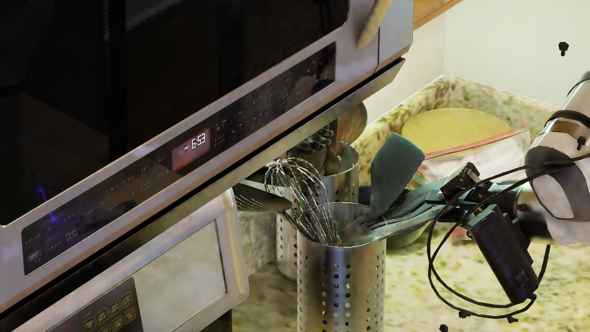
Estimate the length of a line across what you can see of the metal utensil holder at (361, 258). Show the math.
Physical size ≈ 11.9 cm
Edge pixels: (297, 293), (384, 293)
Size in pixels = 384 - 297 = 87 px
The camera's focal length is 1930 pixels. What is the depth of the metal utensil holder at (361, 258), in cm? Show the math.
Depth = focal length · physical size / size in pixels = 1930 · 11.9 / 87 = 264.0 cm
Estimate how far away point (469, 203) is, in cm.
249.1
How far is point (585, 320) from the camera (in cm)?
274.2
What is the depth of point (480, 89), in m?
3.139
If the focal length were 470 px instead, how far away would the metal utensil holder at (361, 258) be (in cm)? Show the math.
Depth = focal length · physical size / size in pixels = 470 · 11.9 / 87 = 64.3 cm
